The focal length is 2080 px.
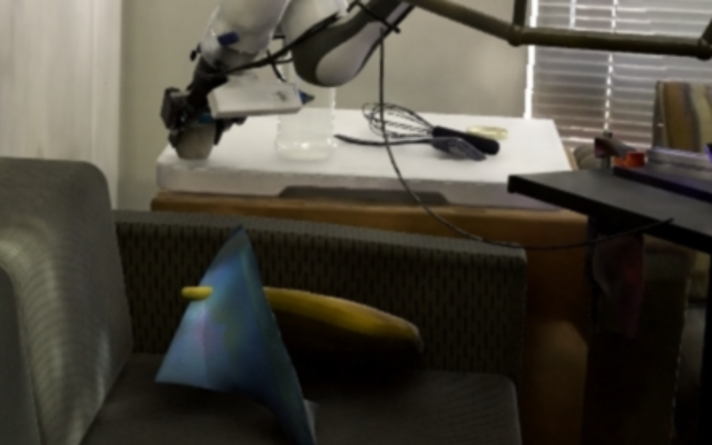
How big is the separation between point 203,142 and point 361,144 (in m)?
0.30

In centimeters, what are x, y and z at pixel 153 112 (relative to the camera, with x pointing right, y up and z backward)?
(-38.4, 21.0, -394.2)

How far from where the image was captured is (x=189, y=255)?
278.3cm

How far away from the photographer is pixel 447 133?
317.8cm

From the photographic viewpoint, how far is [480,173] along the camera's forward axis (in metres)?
2.98

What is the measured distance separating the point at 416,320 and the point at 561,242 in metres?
0.26

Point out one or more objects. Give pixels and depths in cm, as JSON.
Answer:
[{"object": "blue cushion", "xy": [245, 352], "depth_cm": 247.8}, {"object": "yellow cushion", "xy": [305, 318], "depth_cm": 256.8}, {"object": "dark serving spoon", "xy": [440, 142], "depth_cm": 309.3}, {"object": "black whisk", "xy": [477, 144], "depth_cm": 313.6}]

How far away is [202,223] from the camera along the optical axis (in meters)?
2.80

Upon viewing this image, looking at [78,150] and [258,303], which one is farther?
[78,150]

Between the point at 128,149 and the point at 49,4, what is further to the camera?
the point at 128,149

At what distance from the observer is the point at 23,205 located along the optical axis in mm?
2393

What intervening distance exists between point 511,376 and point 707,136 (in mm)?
800

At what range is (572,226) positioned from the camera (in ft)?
9.50

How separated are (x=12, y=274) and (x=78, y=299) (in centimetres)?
30.4

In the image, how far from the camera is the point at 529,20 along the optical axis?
152.67 inches

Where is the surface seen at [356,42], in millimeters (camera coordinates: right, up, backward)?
(1, 237, -2748)

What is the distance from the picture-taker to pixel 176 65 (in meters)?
3.92

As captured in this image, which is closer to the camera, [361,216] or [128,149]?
[361,216]
